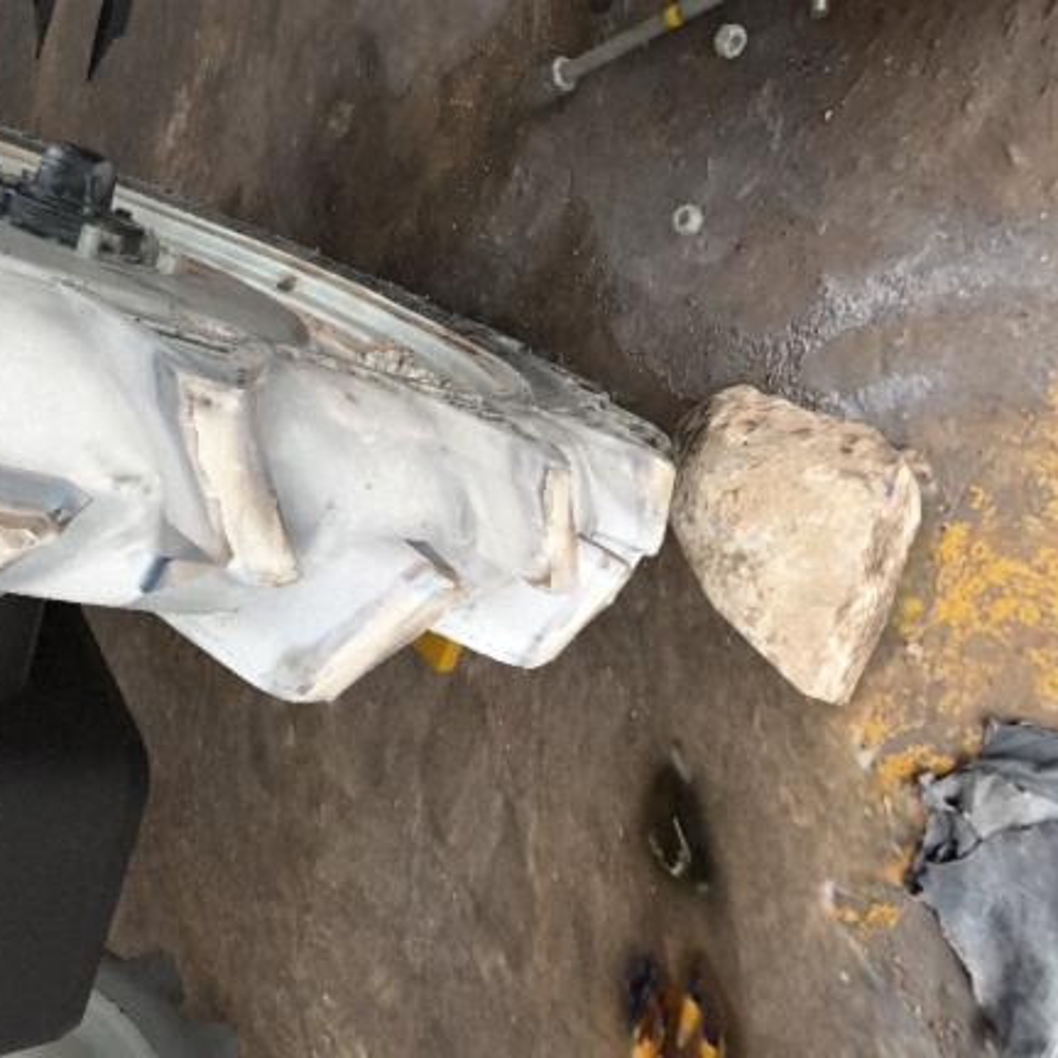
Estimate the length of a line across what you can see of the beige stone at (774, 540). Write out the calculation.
Real size ≈ 15.2 cm
Edges: (741, 634), (820, 412)
Apparent size = √((820 − 741)² + (634 − 412)²) = 236 px
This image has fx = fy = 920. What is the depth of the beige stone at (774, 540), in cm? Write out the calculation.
Depth = focal length × real size / apparent size = 920 × 15.2 / 236 = 59.3 cm
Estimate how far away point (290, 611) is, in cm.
34.5
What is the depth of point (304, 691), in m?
0.333
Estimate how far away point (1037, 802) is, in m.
0.498
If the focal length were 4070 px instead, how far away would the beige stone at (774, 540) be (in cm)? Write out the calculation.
Depth = focal length × real size / apparent size = 4070 × 15.2 / 236 = 262.1 cm
